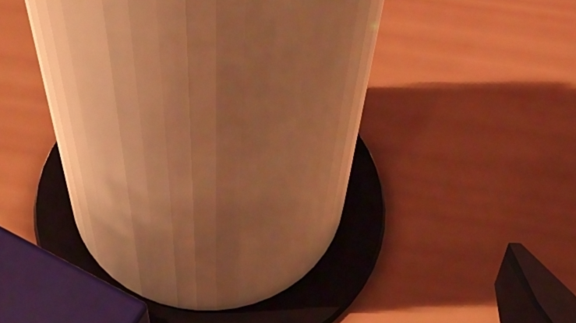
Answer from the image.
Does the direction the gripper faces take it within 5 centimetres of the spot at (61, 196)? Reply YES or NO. NO
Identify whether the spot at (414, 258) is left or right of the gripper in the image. Right
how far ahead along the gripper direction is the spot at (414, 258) 6 centimetres
